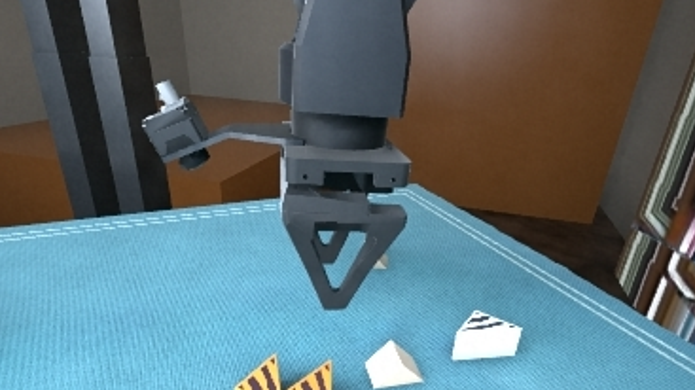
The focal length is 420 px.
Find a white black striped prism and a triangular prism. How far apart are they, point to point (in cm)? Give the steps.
White black striped prism: pixel (480, 334), depth ≈ 34.4 cm
Triangular prism: pixel (394, 372), depth ≈ 31.5 cm
Offset in the image plane ≈ 7.5 cm
Depth offset = 34.4 - 31.5 = 2.9 cm
Distance = √(offset in the image plane² + depth offset²) = √(7.5² + 2.9²) = 8.0 cm
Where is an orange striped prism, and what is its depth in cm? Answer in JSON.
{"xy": [258, 387], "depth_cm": 27.5}
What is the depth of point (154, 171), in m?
0.72
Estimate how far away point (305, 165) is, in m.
0.21
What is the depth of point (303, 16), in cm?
19.3
